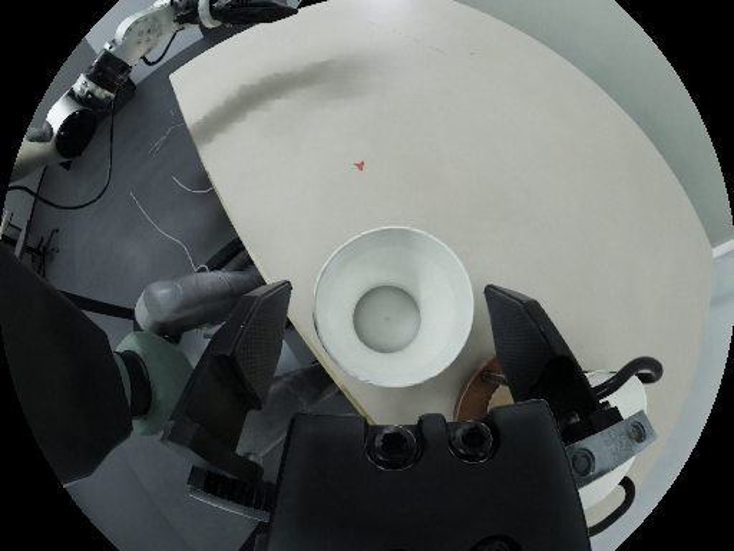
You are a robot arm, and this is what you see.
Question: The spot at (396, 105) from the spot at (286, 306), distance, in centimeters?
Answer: 26.7 cm

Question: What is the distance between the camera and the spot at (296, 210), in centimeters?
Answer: 21.7 cm

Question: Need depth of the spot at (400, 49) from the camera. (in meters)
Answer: 0.291 m

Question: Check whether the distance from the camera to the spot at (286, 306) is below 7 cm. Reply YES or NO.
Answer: NO

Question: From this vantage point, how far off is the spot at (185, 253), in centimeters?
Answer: 106.3 cm

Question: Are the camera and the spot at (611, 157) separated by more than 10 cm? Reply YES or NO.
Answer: YES

